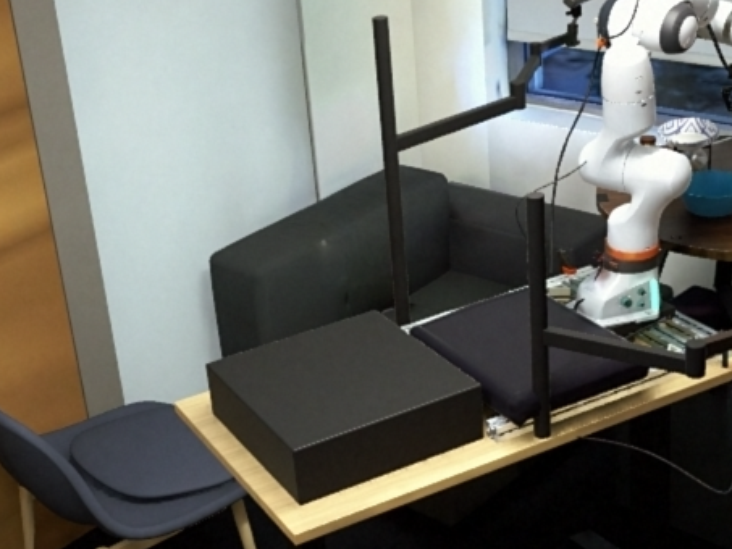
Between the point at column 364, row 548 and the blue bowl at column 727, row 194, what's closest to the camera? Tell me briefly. the blue bowl at column 727, row 194
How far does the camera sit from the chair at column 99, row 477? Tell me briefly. It's about 3.70m away.
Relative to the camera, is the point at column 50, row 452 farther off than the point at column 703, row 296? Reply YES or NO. NO
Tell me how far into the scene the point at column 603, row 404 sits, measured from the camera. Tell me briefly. 2.95m from the camera.
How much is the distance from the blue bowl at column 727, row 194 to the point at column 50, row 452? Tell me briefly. It comes to 1.78m.
